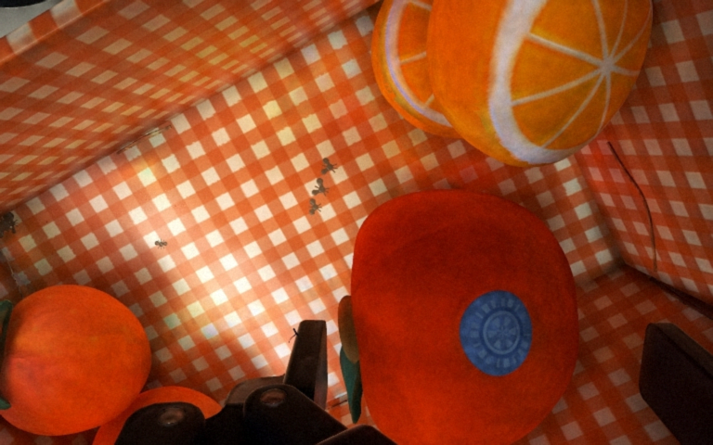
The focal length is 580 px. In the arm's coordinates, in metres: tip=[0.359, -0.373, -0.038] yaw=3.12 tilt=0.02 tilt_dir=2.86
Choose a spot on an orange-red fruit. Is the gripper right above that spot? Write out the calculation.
Orange-red fruit: pixel (68, 338)
Going straight down, the gripper lands at: (448, 269)
Offset right in the image ≈ -0.124 m
Offset up in the image ≈ -0.007 m
Image right, in the arm's axes = (cos(yaw), sin(yaw)) = (cos(3.12), sin(3.12)) = (-1.000, 0.022)
Image up, in the arm's axes = (-sin(yaw), cos(yaw)) = (-0.022, -1.000)
Move = offset right × image right + offset up × image up = -0.124 × (-1.000, 0.022) + (-0.007) × (-0.022, -1.000) = (0.124, 0.004) m
Goal = tip + move = (0.359, -0.373) + (0.124, 0.004) = (0.483, -0.369) m
Length of the move = √(0.124² + 0.004²) = 0.124 m
Lined up (within 0.02 m)? 0.124 ≥ 0.02, so no
